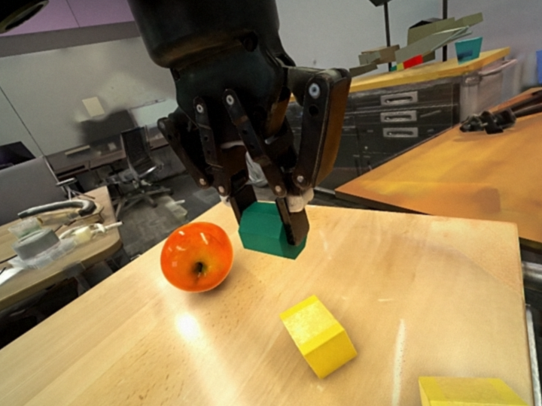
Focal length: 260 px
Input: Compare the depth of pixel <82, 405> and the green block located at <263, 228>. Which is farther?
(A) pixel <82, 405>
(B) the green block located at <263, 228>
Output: A
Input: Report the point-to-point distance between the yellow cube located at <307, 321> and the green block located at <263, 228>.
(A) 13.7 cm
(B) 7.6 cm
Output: B
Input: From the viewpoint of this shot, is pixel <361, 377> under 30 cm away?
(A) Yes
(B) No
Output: A
